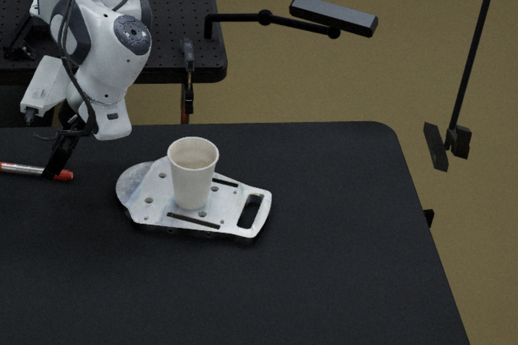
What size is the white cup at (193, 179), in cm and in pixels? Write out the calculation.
True span ~ 13.0 cm
Opposite edges: (193, 136), (193, 209)
Apparent span = 209 - 136 = 73 px
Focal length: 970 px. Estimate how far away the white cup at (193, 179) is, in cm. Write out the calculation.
Distance from the camera = focal length * true span / apparent span = 970 * 13.0 / 73 = 172.7 cm
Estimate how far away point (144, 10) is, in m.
1.656
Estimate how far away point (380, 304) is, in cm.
164.4
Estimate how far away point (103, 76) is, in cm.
156.5
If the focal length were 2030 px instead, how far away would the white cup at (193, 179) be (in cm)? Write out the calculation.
Distance from the camera = focal length * true span / apparent span = 2030 * 13.0 / 73 = 361.5 cm
